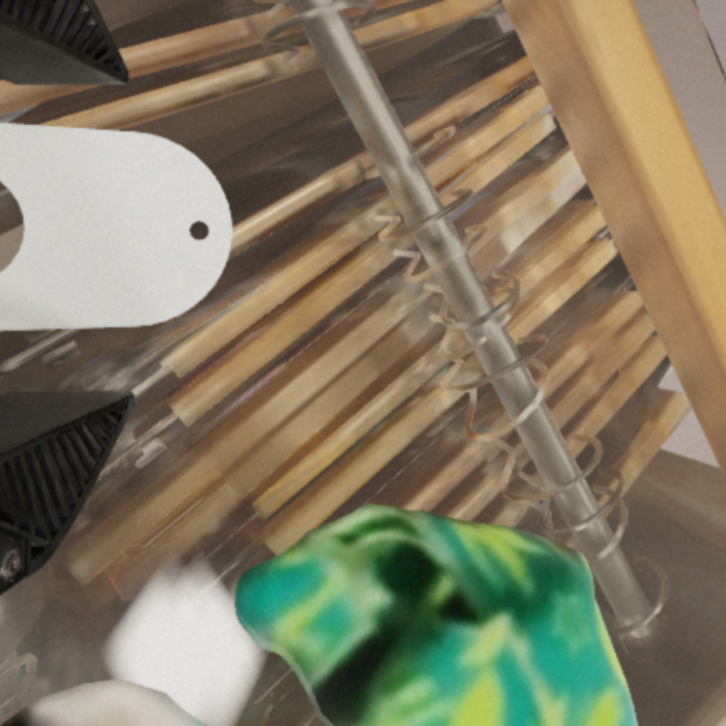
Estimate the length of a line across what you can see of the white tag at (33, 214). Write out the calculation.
True size ≈ 5.0 cm
Endpoints: (33, 125), (33, 330)
Size in pixels = 330 - 125 = 205 px
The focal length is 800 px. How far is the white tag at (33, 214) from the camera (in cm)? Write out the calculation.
Depth = focal length × true size / size in pixels = 800 × 5.0 / 205 = 19.5 cm
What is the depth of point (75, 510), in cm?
15.7
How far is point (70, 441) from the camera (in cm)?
15.6
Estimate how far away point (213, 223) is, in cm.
21.4
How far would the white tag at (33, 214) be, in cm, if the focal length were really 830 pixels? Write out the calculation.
Depth = focal length × true size / size in pixels = 830 × 5.0 / 205 = 20.2 cm
